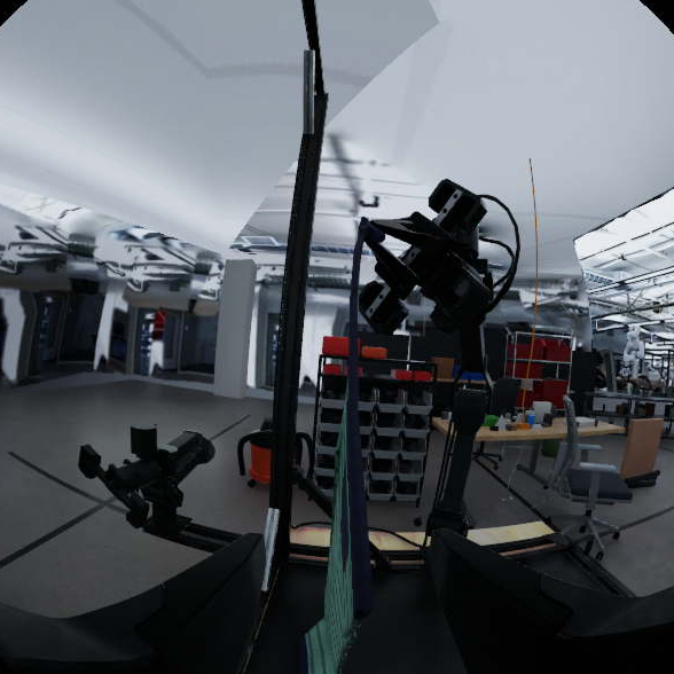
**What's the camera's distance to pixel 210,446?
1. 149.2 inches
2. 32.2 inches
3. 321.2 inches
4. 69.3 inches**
2

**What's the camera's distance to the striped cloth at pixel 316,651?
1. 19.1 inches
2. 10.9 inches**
2

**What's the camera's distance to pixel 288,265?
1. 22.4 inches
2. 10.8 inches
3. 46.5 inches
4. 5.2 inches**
1

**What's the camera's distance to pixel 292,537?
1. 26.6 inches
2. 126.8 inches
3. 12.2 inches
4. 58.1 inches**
1

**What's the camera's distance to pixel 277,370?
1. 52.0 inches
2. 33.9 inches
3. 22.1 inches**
3

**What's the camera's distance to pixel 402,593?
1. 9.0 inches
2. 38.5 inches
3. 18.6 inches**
3

